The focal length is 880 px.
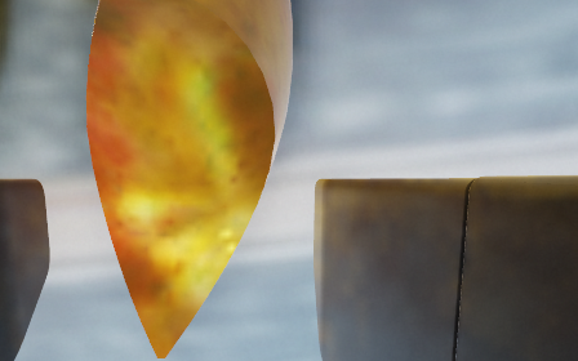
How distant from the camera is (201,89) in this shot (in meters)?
0.099

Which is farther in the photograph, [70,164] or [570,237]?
[70,164]

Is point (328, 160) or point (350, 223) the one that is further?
point (328, 160)

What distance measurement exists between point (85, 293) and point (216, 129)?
0.208 ft

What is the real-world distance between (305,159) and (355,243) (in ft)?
0.227

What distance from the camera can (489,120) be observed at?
0.134 metres

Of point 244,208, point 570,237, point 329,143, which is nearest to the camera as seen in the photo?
point 570,237

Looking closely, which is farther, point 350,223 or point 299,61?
point 299,61

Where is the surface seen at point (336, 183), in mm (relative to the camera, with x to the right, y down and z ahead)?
(4, 0, 75)

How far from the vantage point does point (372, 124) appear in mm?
134

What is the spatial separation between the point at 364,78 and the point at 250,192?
0.091 feet

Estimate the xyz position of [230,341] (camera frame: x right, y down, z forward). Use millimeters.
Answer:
(-11, 30, 164)

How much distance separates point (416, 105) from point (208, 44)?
0.046 m

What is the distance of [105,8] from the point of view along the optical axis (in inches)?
3.50

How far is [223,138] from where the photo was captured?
10.5 cm

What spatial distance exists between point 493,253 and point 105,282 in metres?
0.121

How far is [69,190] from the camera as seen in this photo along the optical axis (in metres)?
0.139

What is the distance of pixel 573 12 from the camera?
123 mm

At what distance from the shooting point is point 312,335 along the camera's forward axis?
16.4cm

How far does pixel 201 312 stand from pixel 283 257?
0.020 meters

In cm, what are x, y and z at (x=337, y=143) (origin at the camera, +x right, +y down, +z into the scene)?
(0.7, -0.6, 13.6)

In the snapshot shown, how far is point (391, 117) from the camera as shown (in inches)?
5.23

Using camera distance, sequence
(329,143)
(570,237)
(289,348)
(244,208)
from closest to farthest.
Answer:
(570,237)
(244,208)
(329,143)
(289,348)
